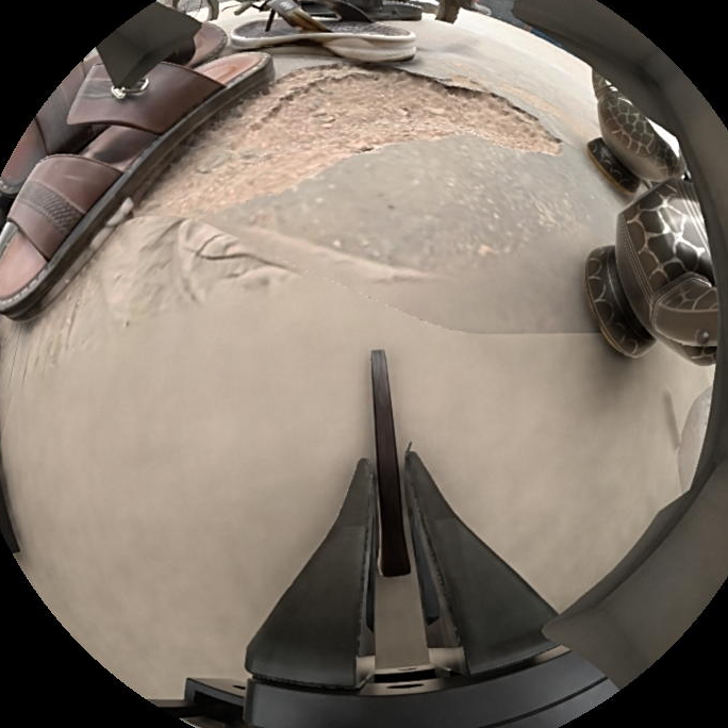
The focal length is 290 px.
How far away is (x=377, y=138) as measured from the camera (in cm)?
15.2

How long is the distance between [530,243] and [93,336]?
0.820ft

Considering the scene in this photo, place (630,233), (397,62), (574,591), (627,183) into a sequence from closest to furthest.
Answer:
(630,233)
(574,591)
(627,183)
(397,62)

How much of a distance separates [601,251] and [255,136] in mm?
248

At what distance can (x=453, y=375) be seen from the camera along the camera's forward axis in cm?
11.5

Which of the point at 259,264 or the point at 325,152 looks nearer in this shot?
the point at 259,264

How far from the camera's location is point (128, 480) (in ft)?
0.315

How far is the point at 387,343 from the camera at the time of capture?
0.116 metres

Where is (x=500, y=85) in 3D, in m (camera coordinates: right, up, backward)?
(0.147, 0.305, -0.180)

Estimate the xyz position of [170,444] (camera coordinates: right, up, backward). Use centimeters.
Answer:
(-8.4, -3.5, -10.2)

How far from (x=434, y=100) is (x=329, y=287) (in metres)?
0.234

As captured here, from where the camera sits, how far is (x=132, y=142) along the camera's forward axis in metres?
0.111

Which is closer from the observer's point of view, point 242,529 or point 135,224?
point 242,529

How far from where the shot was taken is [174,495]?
97mm

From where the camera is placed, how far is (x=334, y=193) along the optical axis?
0.130 m

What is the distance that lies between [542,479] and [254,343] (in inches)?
5.60

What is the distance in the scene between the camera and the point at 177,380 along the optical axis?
4.21 inches
